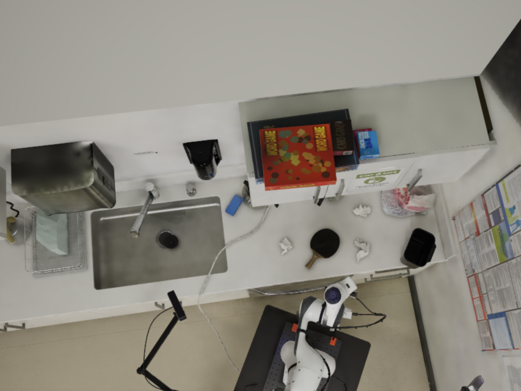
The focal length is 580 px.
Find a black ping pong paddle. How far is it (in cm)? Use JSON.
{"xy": [328, 238], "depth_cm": 317.6}
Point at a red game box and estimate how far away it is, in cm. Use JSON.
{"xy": [296, 158], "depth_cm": 218.5}
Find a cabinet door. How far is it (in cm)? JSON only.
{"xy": [451, 164], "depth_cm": 251.7}
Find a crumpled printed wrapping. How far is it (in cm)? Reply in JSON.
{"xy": [391, 206], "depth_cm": 320.6}
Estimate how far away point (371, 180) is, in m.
2.574
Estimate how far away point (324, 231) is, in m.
3.185
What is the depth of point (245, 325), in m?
3.879
